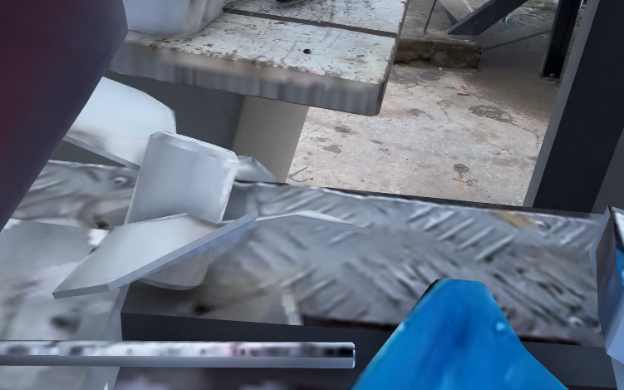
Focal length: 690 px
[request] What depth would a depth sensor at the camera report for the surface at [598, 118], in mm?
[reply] 1182 millimeters.
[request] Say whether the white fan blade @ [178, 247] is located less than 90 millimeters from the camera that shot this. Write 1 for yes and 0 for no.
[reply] 0
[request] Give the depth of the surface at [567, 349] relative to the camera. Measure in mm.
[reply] 249 millimeters.
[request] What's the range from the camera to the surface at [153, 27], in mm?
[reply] 687 millimeters.
